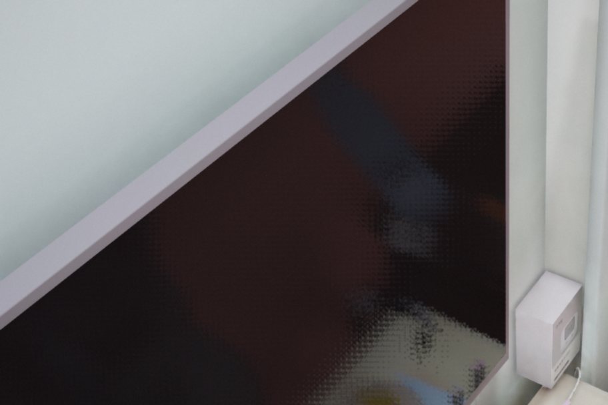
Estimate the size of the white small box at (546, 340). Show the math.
Actual size ≈ 21.1 cm
Endpoints: (544, 386), (550, 272)
Size in the image = √((550 − 544)² + (386 − 272)²) = 114 px
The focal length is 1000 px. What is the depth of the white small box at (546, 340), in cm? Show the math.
Distance = focal length × actual size ÷ size in the image = 1000 × 21.1 ÷ 114 = 185.1 cm
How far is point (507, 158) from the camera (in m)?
1.242
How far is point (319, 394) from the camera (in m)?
1.088
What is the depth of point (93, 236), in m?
0.739
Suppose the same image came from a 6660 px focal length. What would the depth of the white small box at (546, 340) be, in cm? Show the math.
Distance = focal length × actual size ÷ size in the image = 6660 × 21.1 ÷ 114 = 1232.7 cm
